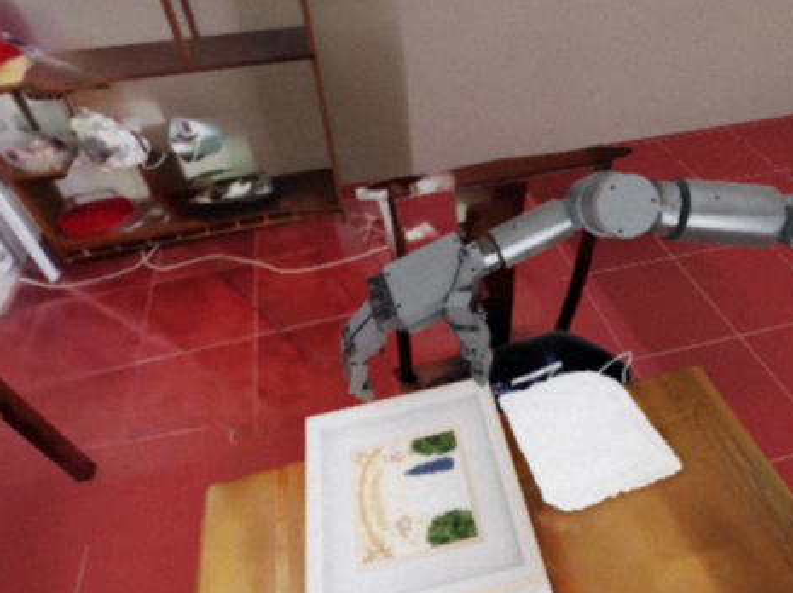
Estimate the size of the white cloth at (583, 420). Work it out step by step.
Actual span ≈ 18.3 cm
Edges: (563, 375), (617, 493)
Apparent span = sqrt((617 - 563)^2 + (493 - 375)^2) = 130 px
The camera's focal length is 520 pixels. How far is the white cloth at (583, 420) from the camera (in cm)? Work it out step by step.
Depth = focal length * actual span / apparent span = 520 * 18.3 / 130 = 73.2 cm
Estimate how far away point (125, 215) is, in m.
2.08
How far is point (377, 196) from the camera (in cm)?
81.7
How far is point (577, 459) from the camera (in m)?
0.70
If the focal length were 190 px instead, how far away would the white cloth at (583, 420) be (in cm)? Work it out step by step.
Depth = focal length * actual span / apparent span = 190 * 18.3 / 130 = 26.7 cm
